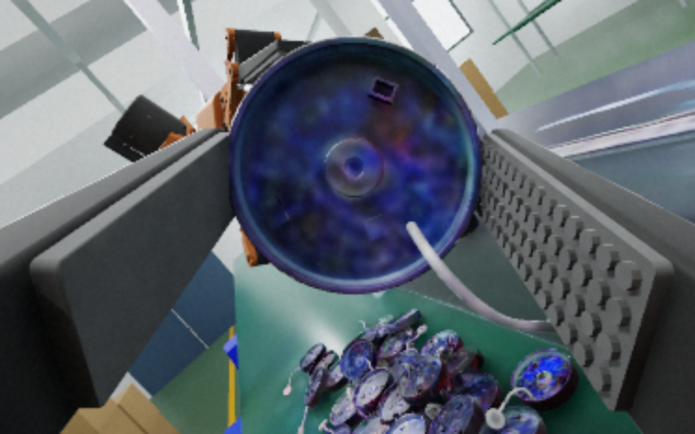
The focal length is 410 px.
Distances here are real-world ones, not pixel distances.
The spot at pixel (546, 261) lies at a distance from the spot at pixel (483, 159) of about 1.5 in.
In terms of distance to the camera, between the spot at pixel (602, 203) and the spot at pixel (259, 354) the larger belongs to the spot at pixel (259, 354).
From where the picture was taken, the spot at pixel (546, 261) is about 2.6 in away.
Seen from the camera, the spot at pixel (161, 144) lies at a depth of 17.0 in.
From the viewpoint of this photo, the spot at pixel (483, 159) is 3.9 in away.
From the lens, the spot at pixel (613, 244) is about 1.9 in away.
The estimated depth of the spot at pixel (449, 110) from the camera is 4.0 in.
